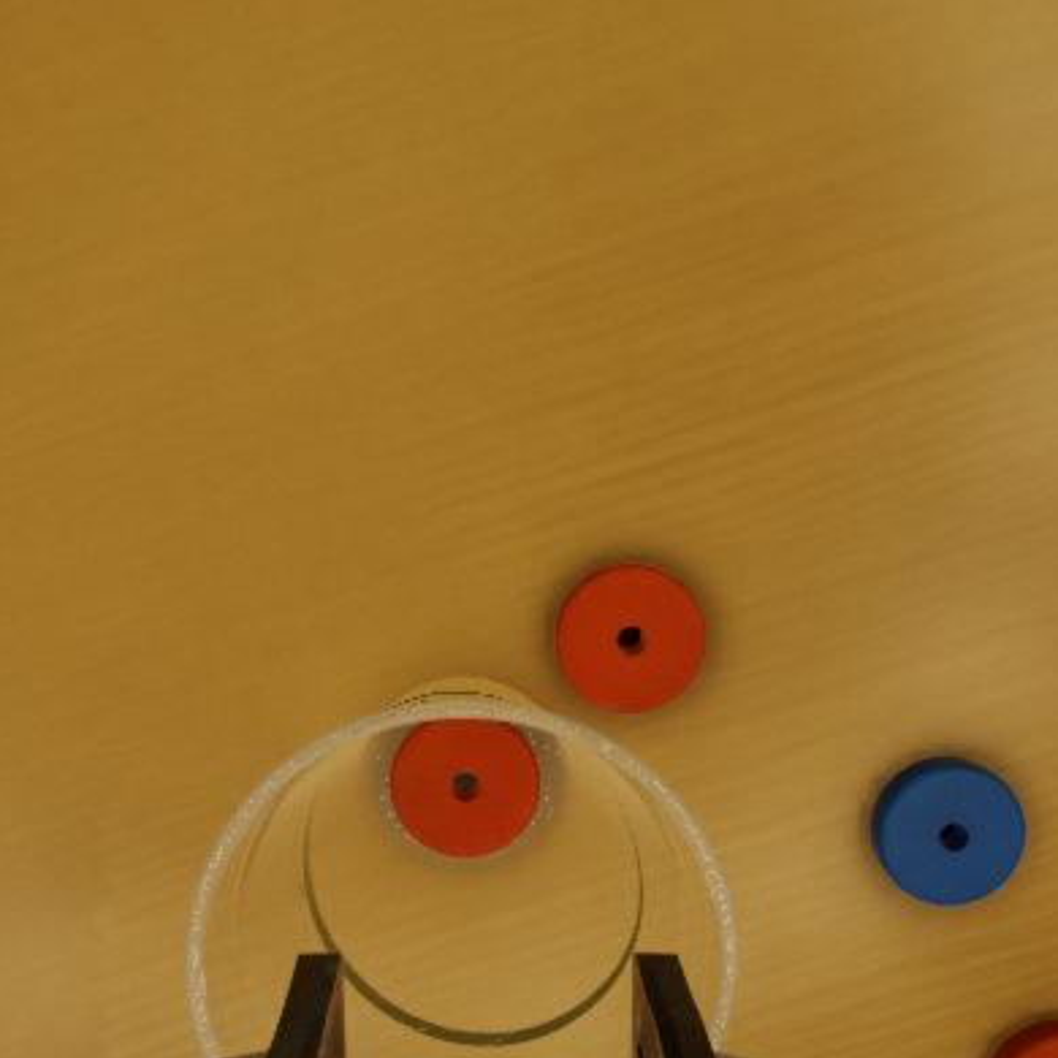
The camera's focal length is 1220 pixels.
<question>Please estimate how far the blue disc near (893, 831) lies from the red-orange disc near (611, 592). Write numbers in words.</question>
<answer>Ninety-six millimetres.</answer>
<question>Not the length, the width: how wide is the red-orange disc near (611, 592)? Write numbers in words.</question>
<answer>Thirty-eight millimetres.</answer>
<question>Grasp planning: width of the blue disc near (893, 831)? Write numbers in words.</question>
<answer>Thirty-eight millimetres.</answer>
